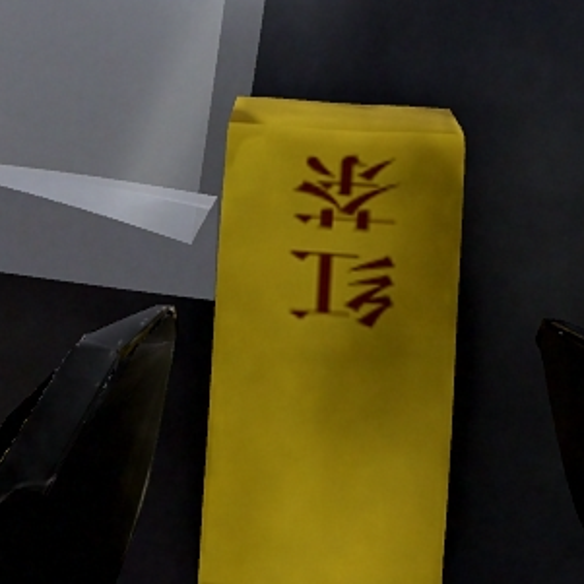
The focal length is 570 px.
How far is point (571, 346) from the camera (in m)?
0.093
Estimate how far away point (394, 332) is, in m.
0.134
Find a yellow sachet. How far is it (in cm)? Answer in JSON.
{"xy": [346, 387], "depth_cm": 13.3}
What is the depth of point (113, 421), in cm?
7.4
